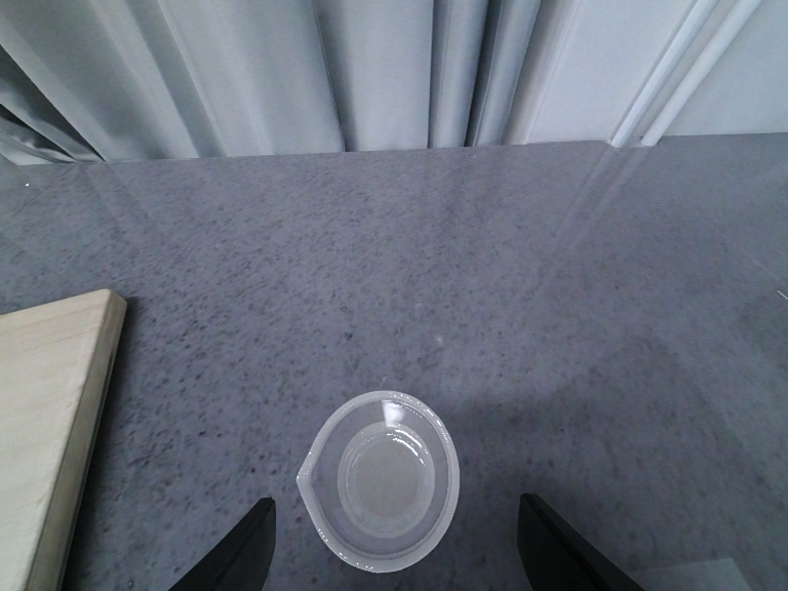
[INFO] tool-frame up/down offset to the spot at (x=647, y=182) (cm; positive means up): 19
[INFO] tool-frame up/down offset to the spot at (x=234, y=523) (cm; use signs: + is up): -3
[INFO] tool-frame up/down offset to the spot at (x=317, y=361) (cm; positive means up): 3
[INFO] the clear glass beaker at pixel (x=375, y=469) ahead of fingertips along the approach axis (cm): 2
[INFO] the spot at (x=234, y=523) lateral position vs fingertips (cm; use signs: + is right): -8
